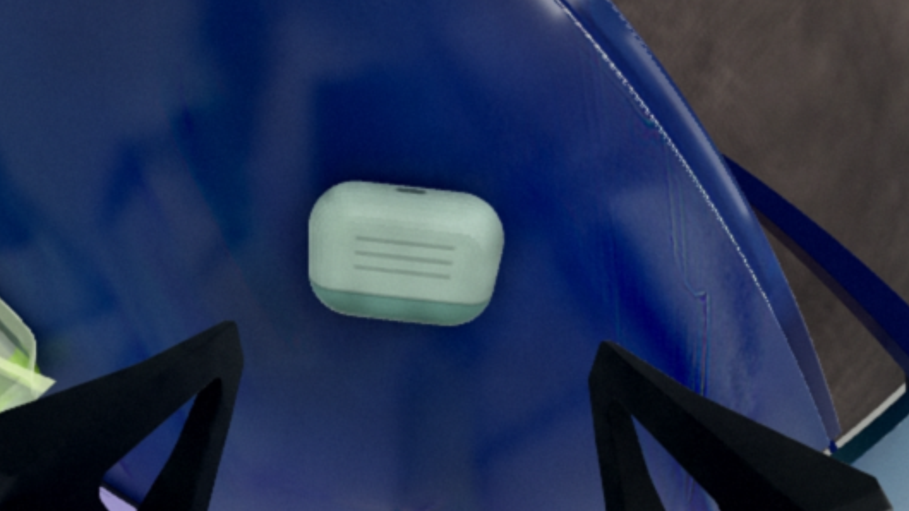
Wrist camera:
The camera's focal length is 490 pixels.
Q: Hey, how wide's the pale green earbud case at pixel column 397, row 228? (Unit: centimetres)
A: 5.8 centimetres.
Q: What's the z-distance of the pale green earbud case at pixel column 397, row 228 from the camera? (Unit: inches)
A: 5.5 inches.
